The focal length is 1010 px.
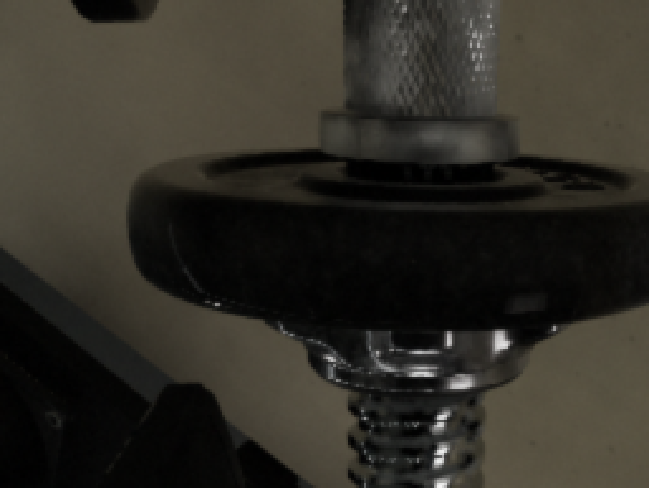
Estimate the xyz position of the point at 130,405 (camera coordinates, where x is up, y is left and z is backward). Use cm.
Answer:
(-6.7, 7.6, -44.5)

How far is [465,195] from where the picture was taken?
15.4 cm

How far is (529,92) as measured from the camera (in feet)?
0.999

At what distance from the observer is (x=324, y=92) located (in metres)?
0.356

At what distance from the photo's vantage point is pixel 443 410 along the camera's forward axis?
169 mm

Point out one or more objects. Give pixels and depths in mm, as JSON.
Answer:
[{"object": "black plate", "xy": [473, 254], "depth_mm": 129}]

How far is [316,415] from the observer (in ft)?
1.379

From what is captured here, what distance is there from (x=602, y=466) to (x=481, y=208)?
0.759 ft

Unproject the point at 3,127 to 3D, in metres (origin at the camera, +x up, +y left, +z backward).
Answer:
(0.048, 0.128, -0.475)

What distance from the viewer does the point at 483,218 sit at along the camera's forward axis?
0.427 ft

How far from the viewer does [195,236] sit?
143mm

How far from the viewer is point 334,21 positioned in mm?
342
